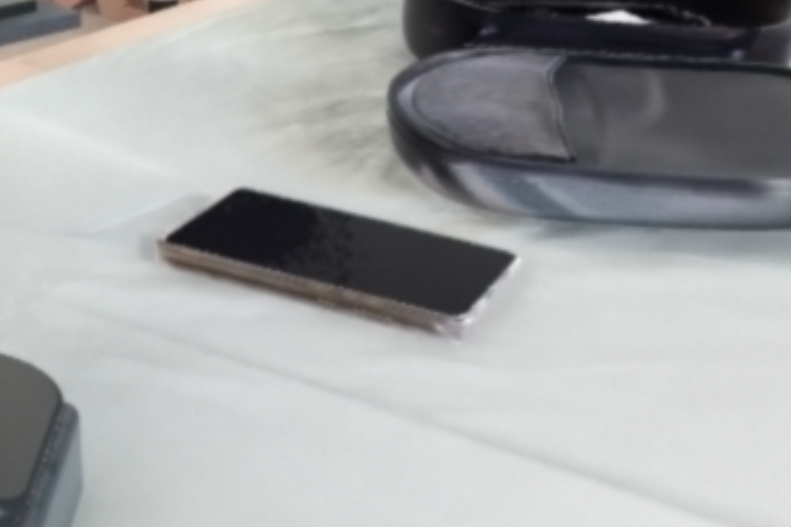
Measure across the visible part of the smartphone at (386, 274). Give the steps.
Actual size ≈ 17.0 cm
Edges: (178, 224), (501, 302)
Apparent size = √((501 - 178)² + (302 - 224)²) = 332 px
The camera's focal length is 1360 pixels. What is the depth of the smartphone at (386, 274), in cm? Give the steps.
Depth = focal length · actual size / apparent size = 1360 · 17.0 / 332 = 69.6 cm
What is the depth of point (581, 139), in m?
0.800
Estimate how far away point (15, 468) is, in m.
0.431
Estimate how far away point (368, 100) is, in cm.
90.2
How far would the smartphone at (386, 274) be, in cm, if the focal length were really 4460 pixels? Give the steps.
Depth = focal length · actual size / apparent size = 4460 · 17.0 / 332 = 228.4 cm
